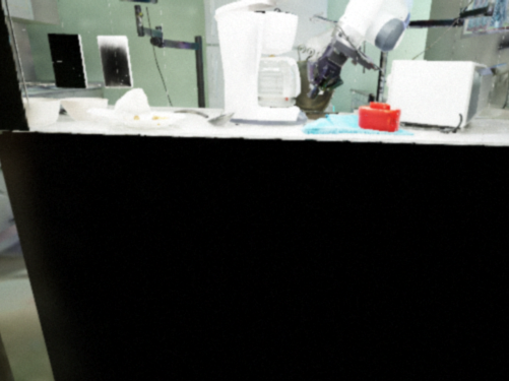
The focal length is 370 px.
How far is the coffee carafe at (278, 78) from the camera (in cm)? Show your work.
Actual span ~ 14.0 cm
Edge pixels: (278, 56), (278, 106)
Span in the image = 106 - 56 = 50 px
Depth = focal length * actual span / span in the image = 370 * 14.0 / 50 = 103.6 cm
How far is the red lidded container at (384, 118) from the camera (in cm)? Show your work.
Actual span ~ 11.7 cm
Edge pixels: (358, 114), (400, 119)
Span in the image = sqrt((400 - 358)**2 + (119 - 114)**2) = 42 px
Depth = focal length * actual span / span in the image = 370 * 11.7 / 42 = 103.1 cm
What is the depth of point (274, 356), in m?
1.16
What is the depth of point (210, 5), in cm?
247.0
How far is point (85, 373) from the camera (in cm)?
117.5
